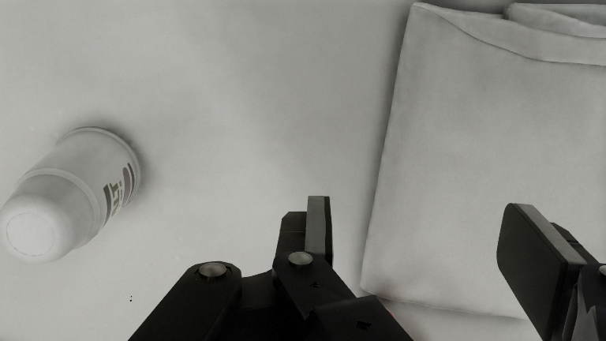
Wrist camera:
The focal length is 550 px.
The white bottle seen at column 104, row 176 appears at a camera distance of 23.2 cm.
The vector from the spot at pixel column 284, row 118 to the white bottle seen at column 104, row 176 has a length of 8.5 cm.
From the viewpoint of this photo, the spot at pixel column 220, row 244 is 28.2 cm away.
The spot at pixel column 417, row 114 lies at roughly 25.0 cm from the camera.
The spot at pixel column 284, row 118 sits 25.9 cm from the camera.
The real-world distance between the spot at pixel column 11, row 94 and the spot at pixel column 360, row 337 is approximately 23.2 cm.
